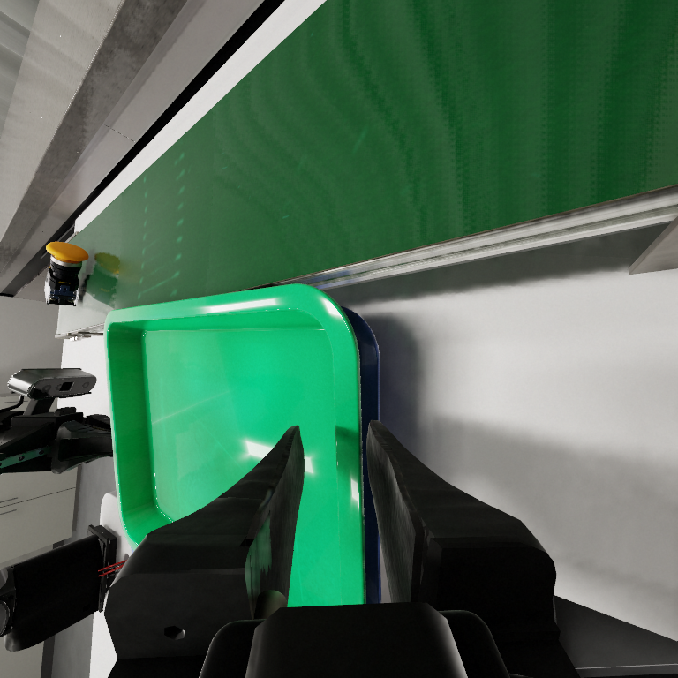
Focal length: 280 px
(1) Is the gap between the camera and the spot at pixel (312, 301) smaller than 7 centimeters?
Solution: Nope
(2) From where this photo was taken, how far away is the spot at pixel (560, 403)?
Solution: Somewhere near 13.2 centimeters.
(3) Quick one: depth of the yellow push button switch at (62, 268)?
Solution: Looks like 33.8 centimeters.
